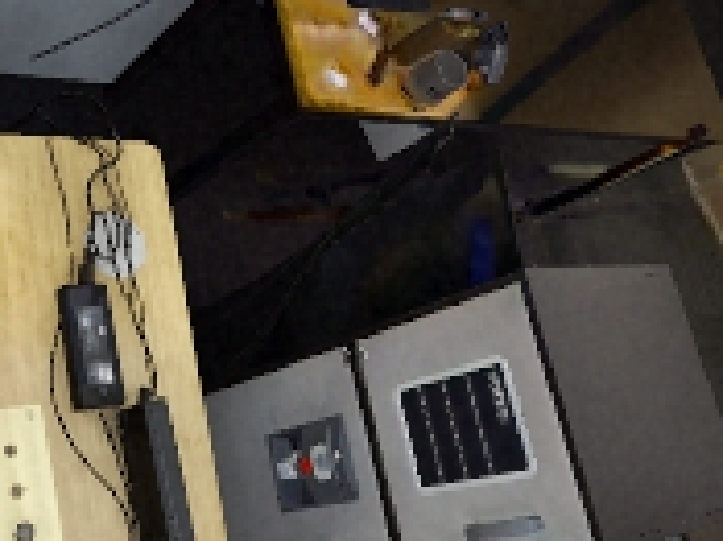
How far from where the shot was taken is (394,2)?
5.794ft

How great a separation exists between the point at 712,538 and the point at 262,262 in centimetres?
146.4

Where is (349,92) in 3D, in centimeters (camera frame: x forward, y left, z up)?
(178.4, 2.8, 33.3)

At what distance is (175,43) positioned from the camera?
204.8 centimetres

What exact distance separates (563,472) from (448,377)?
175 millimetres

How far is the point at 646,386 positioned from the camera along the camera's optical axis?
1177 millimetres

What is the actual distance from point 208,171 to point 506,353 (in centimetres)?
101.3

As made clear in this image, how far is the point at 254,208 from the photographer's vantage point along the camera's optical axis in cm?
248.1

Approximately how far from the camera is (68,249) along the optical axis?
3.935 feet

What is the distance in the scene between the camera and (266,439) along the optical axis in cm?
142.4

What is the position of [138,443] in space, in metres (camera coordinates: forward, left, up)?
(1.148, 0.269, -0.205)

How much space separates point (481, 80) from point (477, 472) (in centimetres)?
111.7

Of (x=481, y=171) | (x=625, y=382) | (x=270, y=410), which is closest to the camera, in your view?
(x=625, y=382)

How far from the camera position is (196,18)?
196.6cm

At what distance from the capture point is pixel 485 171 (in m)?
1.56

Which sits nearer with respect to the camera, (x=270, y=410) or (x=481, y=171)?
(x=270, y=410)
